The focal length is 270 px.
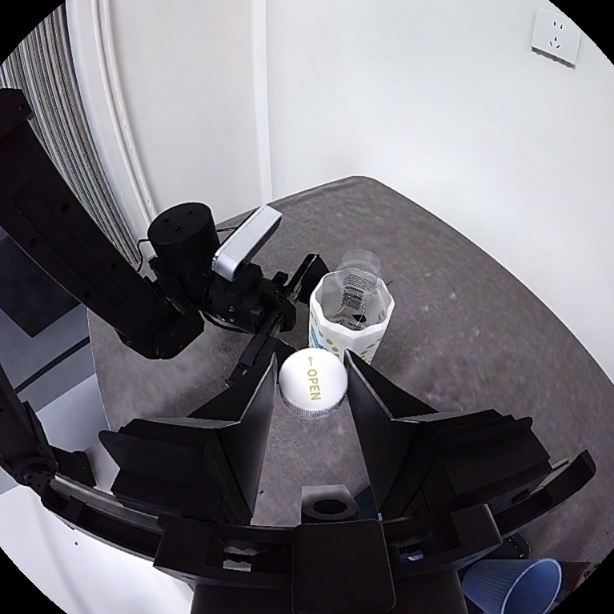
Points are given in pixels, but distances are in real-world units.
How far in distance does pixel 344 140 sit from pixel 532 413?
2.652 ft

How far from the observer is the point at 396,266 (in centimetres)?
46.7

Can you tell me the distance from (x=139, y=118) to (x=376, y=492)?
1071 millimetres

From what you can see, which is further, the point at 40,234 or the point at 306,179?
the point at 306,179

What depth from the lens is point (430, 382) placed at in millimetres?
334

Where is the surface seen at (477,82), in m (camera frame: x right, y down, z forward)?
(0.326, -0.428, 0.310)

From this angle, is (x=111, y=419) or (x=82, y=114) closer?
(x=111, y=419)

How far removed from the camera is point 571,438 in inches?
9.87

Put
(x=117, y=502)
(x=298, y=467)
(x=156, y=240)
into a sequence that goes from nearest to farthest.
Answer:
1. (x=117, y=502)
2. (x=156, y=240)
3. (x=298, y=467)

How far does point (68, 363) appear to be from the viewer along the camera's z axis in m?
1.091

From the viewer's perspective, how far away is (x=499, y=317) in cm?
39.9

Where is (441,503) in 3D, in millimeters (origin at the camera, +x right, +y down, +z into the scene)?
(29, 42, 41)

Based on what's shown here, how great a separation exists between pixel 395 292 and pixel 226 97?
0.940 meters

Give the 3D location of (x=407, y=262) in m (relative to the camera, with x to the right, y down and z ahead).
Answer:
(0.188, -0.082, 0.473)

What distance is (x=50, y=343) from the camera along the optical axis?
3.792 ft

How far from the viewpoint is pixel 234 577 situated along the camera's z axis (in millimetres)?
21

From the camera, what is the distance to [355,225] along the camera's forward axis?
53.8 cm

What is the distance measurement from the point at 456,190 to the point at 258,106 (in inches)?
33.08

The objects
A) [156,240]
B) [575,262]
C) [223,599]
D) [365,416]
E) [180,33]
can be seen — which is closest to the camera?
[223,599]

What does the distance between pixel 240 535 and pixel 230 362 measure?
0.330 metres

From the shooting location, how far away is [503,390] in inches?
12.54

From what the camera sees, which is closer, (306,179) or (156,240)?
(156,240)

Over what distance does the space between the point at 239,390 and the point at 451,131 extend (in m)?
0.617
